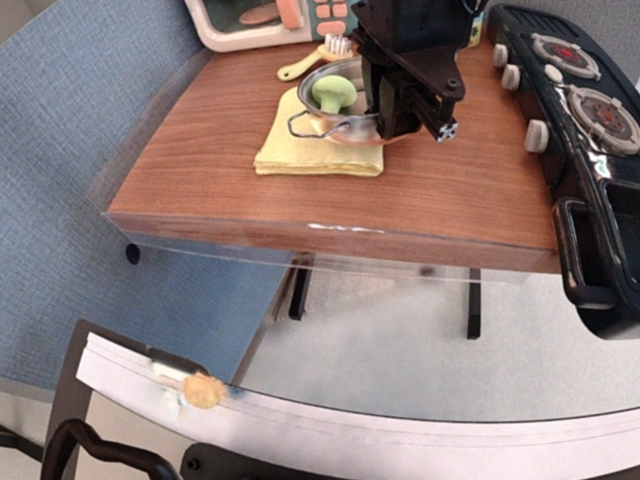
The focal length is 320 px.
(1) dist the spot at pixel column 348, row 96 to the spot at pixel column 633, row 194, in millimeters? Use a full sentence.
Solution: A string stretched from the spot at pixel column 348, row 96 to the spot at pixel column 633, row 194 would measure 230 mm.
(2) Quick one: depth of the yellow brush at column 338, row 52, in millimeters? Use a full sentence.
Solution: The camera is separated from the yellow brush at column 338, row 52 by 310 mm.
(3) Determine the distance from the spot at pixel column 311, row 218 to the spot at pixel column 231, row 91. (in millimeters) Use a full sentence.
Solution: From the spot at pixel column 311, row 218 to the spot at pixel column 231, row 91 it is 217 mm.
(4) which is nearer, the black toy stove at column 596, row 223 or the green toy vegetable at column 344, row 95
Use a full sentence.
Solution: Comparing the black toy stove at column 596, row 223 and the green toy vegetable at column 344, row 95, the smaller distance from the camera belongs to the black toy stove.
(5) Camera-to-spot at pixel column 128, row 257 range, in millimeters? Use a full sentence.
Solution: The spot at pixel column 128, row 257 has a depth from the camera of 400 mm.
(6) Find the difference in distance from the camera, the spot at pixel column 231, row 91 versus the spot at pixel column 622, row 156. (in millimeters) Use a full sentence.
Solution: The range offset of the spot at pixel column 231, row 91 beyond the spot at pixel column 622, row 156 is 173 mm.
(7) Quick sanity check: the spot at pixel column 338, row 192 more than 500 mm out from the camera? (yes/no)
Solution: No.
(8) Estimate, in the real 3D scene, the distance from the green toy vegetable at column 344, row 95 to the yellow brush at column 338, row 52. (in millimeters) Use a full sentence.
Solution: A string stretched from the green toy vegetable at column 344, row 95 to the yellow brush at column 338, row 52 would measure 138 mm.
